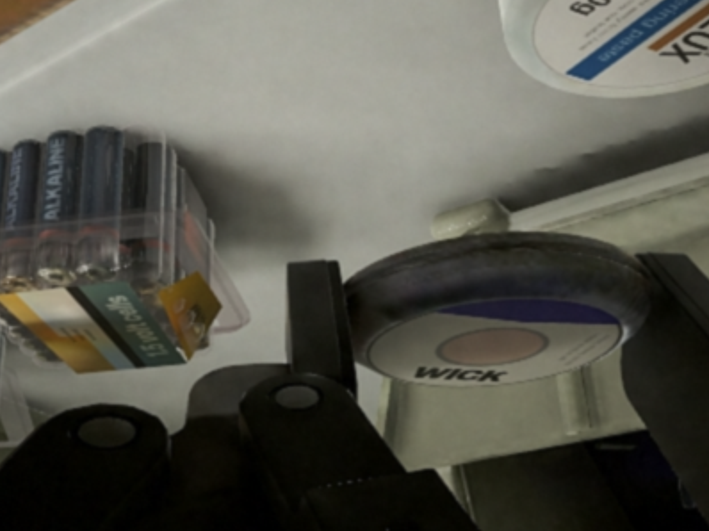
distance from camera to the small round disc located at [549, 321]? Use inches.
~5.8in
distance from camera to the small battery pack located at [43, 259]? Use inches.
~11.0in
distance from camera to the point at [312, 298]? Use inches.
~5.6in
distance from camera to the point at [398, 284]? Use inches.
~5.5in
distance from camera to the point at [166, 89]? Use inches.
~11.2in
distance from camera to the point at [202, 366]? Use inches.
~18.3in
